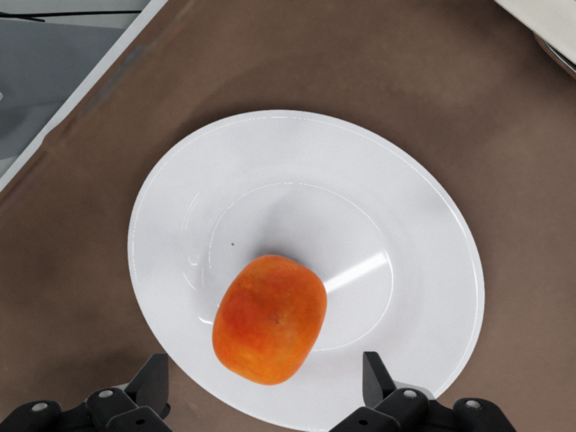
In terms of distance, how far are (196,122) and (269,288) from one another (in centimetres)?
11.9

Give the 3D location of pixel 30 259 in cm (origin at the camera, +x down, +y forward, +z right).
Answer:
(3.7, 35.3, -22.3)

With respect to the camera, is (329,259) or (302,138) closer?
(302,138)

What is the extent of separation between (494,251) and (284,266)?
0.411 ft

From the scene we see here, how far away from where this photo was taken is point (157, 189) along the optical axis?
0.252m

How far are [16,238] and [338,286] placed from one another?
10.99 inches

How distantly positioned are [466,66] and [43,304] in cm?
38.6

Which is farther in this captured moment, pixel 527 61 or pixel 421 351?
pixel 421 351

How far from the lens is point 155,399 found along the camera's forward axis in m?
0.162

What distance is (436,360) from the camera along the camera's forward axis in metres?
0.247

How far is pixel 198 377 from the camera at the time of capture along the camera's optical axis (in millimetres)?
301

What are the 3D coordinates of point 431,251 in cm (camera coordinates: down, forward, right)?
(2.0, 22.8, 8.0)

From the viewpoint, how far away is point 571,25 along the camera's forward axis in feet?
0.568

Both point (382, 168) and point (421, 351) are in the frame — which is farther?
point (421, 351)

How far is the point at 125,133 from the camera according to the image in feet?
0.921

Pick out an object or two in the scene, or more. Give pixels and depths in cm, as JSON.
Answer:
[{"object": "orange fruit", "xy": [247, 320], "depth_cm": 21.5}]

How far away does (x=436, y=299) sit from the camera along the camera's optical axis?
238 mm

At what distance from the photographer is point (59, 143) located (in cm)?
29.5
